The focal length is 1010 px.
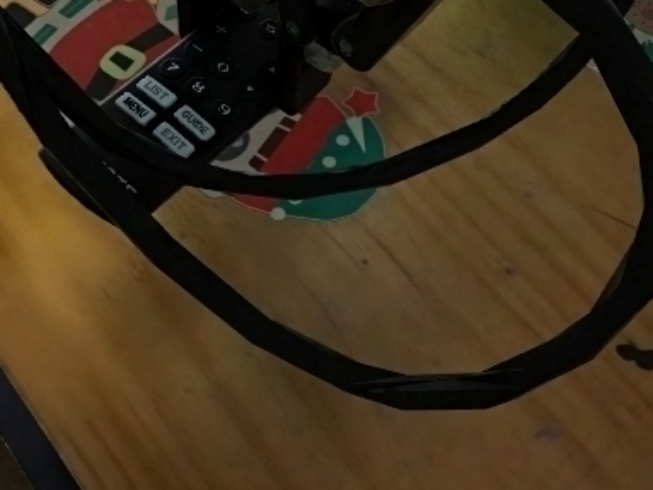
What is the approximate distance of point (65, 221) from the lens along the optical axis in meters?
0.339

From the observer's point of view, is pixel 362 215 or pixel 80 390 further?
pixel 362 215

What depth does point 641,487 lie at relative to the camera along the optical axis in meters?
0.306

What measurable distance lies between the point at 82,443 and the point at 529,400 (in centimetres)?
13.7

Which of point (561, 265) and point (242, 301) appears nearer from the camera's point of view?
point (242, 301)

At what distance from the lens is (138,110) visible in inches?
11.91

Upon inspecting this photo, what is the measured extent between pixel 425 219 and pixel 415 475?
90mm

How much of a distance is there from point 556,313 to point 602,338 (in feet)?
0.679

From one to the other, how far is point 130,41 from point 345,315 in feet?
0.453

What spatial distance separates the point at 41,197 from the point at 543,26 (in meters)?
0.203

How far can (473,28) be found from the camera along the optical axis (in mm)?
394

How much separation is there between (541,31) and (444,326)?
5.40 inches

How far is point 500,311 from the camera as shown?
332 millimetres

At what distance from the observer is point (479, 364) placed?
322 millimetres

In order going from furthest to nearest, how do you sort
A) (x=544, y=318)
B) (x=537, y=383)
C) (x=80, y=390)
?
1. (x=544, y=318)
2. (x=80, y=390)
3. (x=537, y=383)

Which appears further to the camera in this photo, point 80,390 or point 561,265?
point 561,265

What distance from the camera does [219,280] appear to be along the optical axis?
0.155m

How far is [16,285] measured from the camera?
325mm

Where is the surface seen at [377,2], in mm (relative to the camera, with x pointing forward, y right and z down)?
(126, 6, -30)

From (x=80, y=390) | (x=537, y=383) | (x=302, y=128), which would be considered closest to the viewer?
(x=537, y=383)

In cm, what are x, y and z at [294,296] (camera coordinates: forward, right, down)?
(33.0, -1.1, 1.7)

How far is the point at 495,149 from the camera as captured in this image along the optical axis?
1.199 ft

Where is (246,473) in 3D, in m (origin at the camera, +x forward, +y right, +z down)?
(0.300, -0.024, 0.067)
